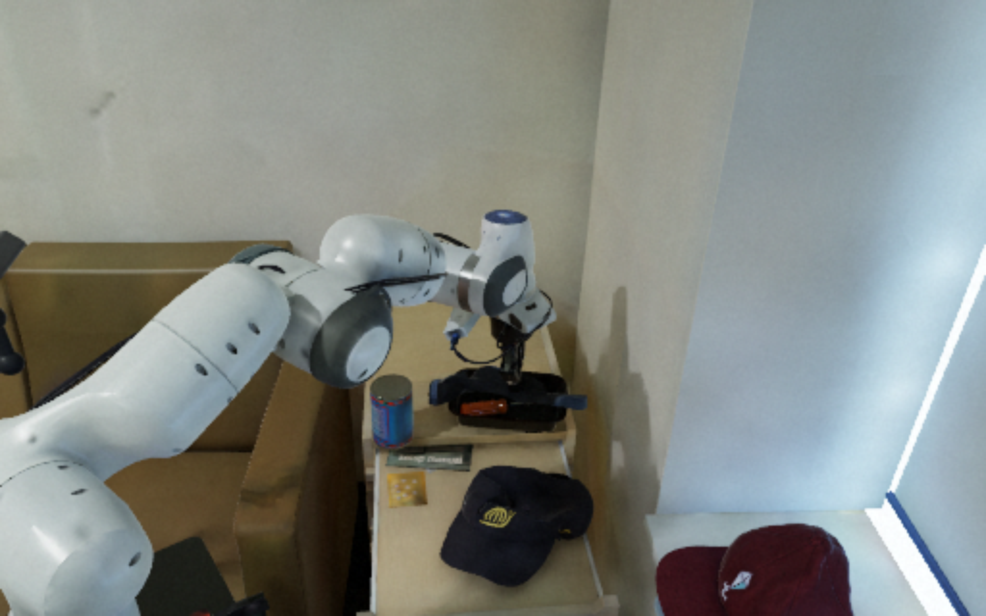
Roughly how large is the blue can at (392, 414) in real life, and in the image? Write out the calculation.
Actual span ≈ 13.3 cm
Opposite edges: (390, 373), (394, 448)
Apparent span = sqrt((394 - 390)^2 + (448 - 373)^2) = 75 px
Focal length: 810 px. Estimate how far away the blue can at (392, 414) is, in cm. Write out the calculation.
Depth = focal length * actual span / apparent span = 810 * 13.3 / 75 = 143.6 cm
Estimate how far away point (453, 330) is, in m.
1.328
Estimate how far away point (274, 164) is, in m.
1.751
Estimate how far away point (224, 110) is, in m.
1.684
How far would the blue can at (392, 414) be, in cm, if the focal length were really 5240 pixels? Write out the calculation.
Depth = focal length * actual span / apparent span = 5240 * 13.3 / 75 = 929.2 cm
